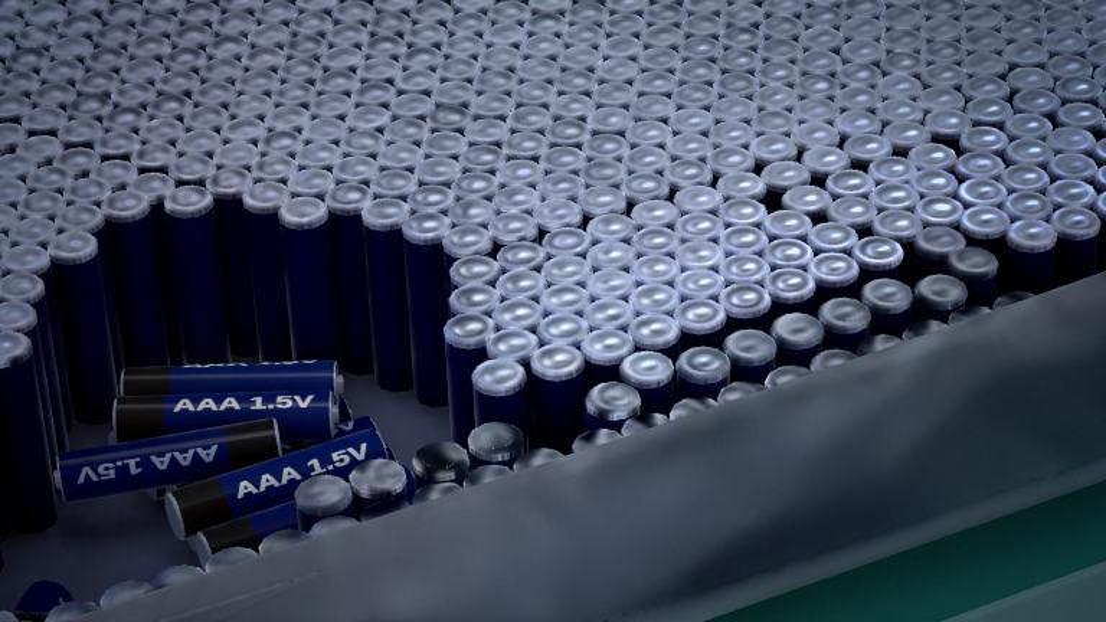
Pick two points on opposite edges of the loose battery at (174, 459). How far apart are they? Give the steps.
Physical size ≈ 4.4 cm
Edge pixels: (54, 479), (279, 442)
Apparent size = √((279 - 54)² + (479 - 442)²) = 228 px
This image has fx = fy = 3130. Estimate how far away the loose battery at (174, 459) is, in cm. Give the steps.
Distance = focal length × physical size / apparent size = 3130 × 4.4 / 228 = 60.4 cm
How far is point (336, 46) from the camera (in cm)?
69.0
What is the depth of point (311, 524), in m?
0.558
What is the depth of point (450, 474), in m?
0.562
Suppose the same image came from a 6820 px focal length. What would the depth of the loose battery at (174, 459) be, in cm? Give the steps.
Distance = focal length × physical size / apparent size = 6820 × 4.4 / 228 = 131.6 cm
